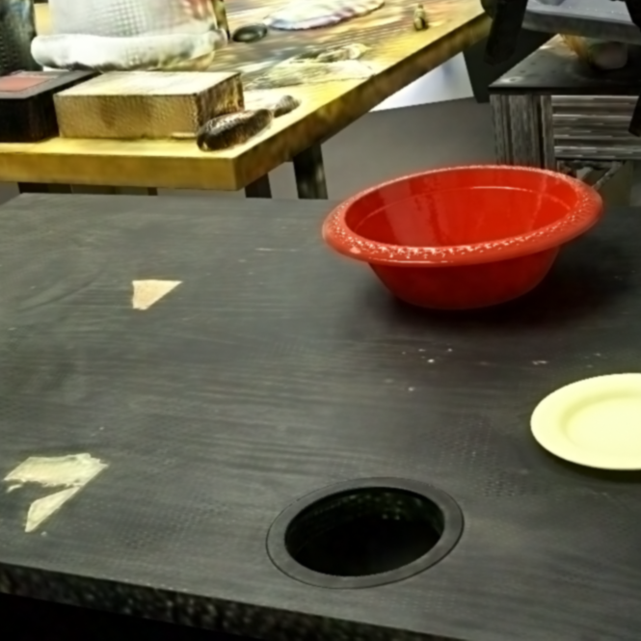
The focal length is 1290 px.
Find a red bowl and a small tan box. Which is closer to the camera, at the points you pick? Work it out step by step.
Red bowl: pixel (465, 221), depth ≈ 88.4 cm
Small tan box: pixel (79, 118), depth ≈ 120.6 cm
Compare the depths: 88.4 < 120.6
Closer to the camera: red bowl
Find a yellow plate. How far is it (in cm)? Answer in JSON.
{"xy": [574, 423], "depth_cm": 64.1}
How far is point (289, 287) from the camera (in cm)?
86.5
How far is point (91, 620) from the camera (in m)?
0.586
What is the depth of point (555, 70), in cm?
101.3
